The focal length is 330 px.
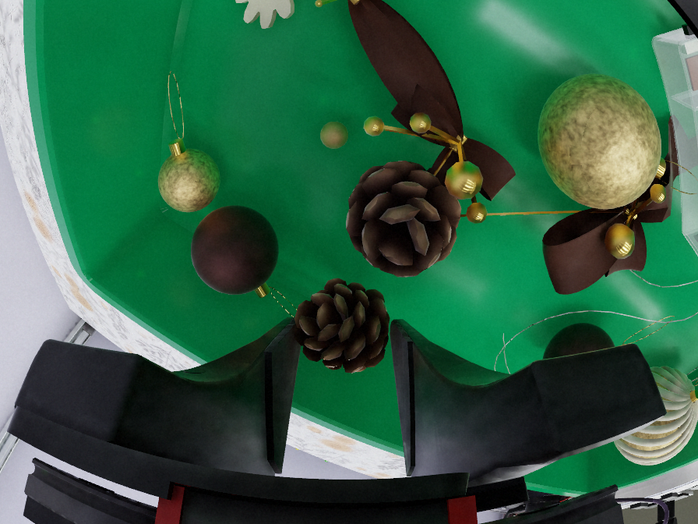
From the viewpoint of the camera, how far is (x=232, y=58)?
0.10 metres

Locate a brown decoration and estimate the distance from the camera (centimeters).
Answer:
(403, 236), 10.0 centimeters

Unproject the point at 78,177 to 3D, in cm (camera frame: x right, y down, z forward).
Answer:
(-10.3, -3.2, 9.4)

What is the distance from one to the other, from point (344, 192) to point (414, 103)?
5.2 centimetres

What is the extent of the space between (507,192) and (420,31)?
6.3cm

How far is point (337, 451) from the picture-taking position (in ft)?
1.36

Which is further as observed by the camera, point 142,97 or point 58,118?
point 142,97

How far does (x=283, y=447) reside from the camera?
11.3 cm

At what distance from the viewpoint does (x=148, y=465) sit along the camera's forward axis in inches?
0.99

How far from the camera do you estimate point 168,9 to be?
0.08m

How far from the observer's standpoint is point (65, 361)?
0.03 metres

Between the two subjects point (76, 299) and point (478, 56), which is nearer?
point (478, 56)

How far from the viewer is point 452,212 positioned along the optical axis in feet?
0.31

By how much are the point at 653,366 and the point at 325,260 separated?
8.47 inches

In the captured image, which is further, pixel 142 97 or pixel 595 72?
pixel 142 97

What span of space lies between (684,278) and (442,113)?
14.5 cm

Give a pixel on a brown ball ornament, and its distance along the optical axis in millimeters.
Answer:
[248, 259], 126 millimeters

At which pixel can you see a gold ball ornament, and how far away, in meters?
(618, 143), 0.055 meters

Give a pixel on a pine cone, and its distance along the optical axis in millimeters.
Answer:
(340, 309), 120 millimeters

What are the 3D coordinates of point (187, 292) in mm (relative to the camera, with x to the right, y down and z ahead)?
(-80, 16, 151)

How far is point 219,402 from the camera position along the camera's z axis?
0.06m
